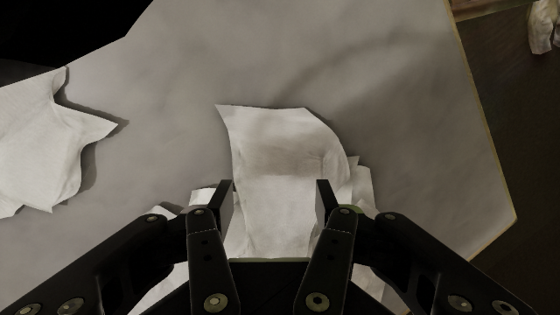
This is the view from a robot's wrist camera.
Question: Please report the distance between the lens and pixel (108, 243). Use m. A rough figure will do. Reply in plain English.
Answer: Maybe 0.10 m.

Question: Tell me whether pixel (34, 304) is closer to the camera than pixel (387, 80).
Answer: yes

Question: Which is more close to camera, pixel (360, 165) or pixel (115, 145)? Reply in plain English.
Answer: Pretty sure it's pixel (115, 145).

Question: does pixel (400, 122) exceed 0.2 m in distance from the camera
Answer: yes

Question: Checking: how far is pixel (180, 149) from my camera right now (m)? A rough figure will do. Reply in plain English.
Answer: Roughly 0.23 m from the viewpoint.

Question: Next, the distance between pixel (400, 122) and pixel (387, 80). Use m. A rough figure will do. Reply in plain English.
Answer: Just about 0.05 m.

